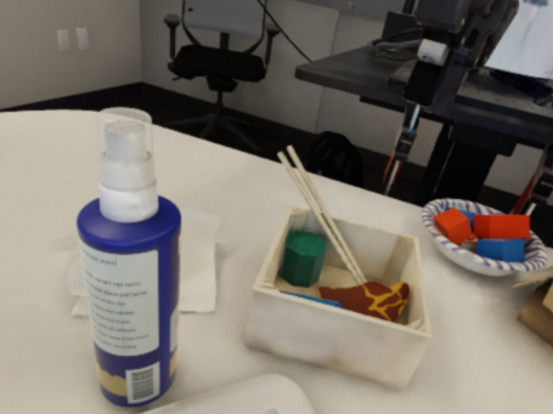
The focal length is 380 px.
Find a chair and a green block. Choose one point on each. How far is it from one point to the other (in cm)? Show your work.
Chair: pixel (190, 67), depth ≈ 199.1 cm
Green block: pixel (300, 250), depth ≈ 35.9 cm
Offset across the image ≈ 96.8 cm
Depth offset = 199.1 - 35.9 = 163.2 cm
Straight-line distance = √(offset across the image² + depth offset²) = √(96.8² + 163.2²) = 189.7 cm
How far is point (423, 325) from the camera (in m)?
0.275
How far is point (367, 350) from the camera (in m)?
0.284
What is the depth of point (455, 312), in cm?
39.0
